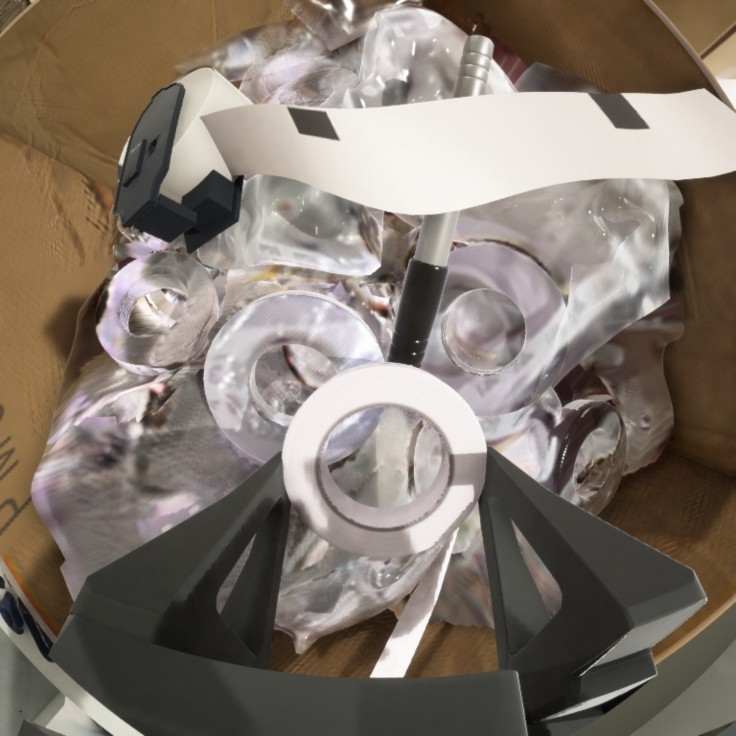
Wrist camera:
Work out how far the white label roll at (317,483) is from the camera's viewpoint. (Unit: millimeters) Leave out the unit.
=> 107
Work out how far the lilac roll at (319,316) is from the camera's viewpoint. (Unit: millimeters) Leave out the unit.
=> 125
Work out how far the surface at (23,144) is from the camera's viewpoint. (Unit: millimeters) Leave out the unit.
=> 124
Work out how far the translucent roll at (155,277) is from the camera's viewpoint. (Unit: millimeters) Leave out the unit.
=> 160
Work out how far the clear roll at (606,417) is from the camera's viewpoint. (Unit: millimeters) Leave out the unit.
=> 155
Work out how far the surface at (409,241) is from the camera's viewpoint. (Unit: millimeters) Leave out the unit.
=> 154
